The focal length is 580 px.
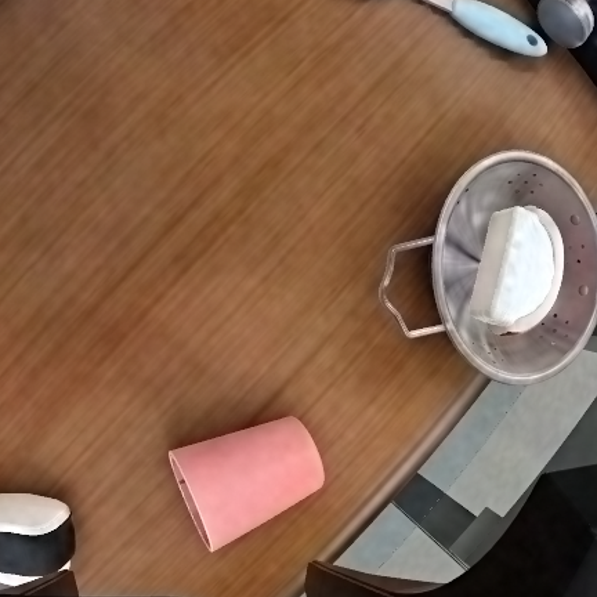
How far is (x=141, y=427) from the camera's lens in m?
0.227

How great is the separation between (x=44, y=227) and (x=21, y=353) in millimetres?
51

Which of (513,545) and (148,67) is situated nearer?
(513,545)

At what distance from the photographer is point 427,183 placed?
0.258 m

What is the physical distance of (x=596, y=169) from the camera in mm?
291

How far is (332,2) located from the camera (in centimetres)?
23.8

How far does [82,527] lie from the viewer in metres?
0.222

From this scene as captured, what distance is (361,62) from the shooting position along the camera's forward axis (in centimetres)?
24.4

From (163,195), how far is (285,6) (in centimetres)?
10.0

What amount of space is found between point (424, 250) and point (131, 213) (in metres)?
0.129

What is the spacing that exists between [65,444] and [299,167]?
0.150 meters

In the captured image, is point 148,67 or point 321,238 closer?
point 148,67

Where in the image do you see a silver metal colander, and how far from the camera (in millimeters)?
(456, 248), 256 millimeters

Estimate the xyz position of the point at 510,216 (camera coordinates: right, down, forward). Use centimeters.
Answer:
(9.2, -3.6, 23.8)

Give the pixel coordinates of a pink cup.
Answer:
(264,463)

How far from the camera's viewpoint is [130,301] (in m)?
0.221

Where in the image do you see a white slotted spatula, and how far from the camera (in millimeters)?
(503, 31), 253 millimeters

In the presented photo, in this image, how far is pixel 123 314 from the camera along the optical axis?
0.725 ft

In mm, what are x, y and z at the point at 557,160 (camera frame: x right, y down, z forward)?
(138, -72, 282)

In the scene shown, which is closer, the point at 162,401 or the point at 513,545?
the point at 513,545
